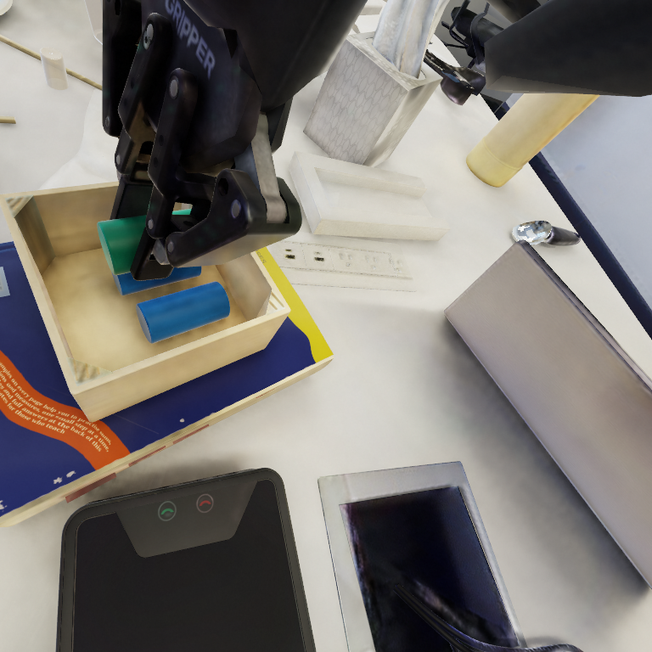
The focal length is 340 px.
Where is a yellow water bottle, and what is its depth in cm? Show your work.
Pixel: (519, 125)
Opposite edges: (511, 107), (546, 145)
Apparent span = sqrt((546 - 511)^2 + (145 - 107)^2) = 52 px
Physical span: about 8.8 cm
Depth = focal length * physical span / apparent span = 340 * 8.8 / 52 = 57.5 cm
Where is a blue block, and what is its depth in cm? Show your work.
Pixel: (192, 309)
Opposite edges: (140, 325), (227, 296)
Apparent span = sqrt((227 - 140)^2 + (325 - 296)^2) = 92 px
Physical span: about 6.3 cm
Depth = focal length * physical span / apparent span = 340 * 6.3 / 92 = 23.3 cm
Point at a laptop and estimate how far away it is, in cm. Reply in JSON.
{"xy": [632, 448], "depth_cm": 23.2}
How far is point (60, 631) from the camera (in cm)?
14.9
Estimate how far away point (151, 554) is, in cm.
17.1
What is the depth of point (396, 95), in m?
0.418
